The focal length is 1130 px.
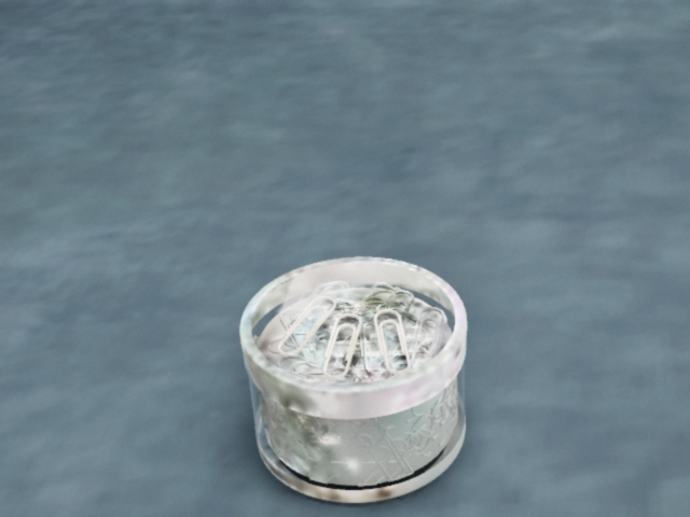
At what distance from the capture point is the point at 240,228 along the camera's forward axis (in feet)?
1.341

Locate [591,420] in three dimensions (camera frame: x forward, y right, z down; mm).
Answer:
(309, 67, 44)

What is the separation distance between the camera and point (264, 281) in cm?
37.8

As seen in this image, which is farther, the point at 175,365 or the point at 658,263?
the point at 658,263

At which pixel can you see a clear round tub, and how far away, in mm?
(413, 437), 280 mm

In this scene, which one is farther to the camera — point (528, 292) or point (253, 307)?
point (528, 292)

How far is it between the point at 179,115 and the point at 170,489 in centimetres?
23.4

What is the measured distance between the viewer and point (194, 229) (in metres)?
0.410

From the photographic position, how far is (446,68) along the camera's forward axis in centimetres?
51.8

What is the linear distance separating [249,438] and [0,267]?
0.446ft

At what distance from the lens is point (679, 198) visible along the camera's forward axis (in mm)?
405

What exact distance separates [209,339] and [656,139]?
0.664ft

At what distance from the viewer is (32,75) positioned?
1.788 ft

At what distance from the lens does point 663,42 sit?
526 mm

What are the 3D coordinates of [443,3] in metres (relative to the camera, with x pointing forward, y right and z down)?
(0.589, 0.052, -0.133)

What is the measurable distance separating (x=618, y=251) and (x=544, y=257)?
0.081 feet

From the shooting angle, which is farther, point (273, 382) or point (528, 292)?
point (528, 292)

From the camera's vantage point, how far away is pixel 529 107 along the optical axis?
47.8 cm
